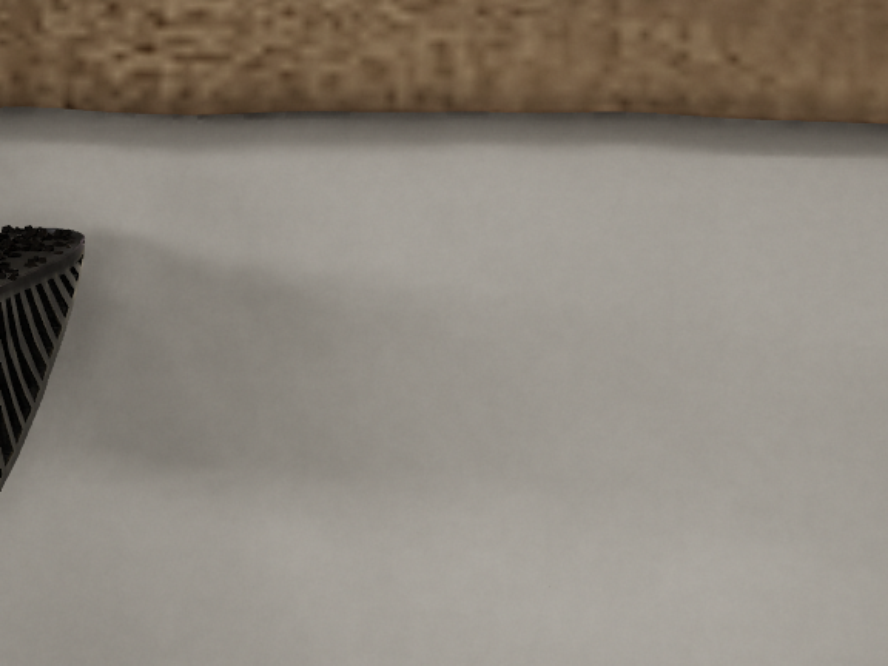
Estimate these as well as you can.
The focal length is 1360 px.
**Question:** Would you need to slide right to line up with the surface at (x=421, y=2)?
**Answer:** yes

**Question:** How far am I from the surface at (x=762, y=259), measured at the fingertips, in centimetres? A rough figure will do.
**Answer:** about 11 centimetres

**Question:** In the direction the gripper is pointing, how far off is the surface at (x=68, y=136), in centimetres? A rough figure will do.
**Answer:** about 1 centimetre

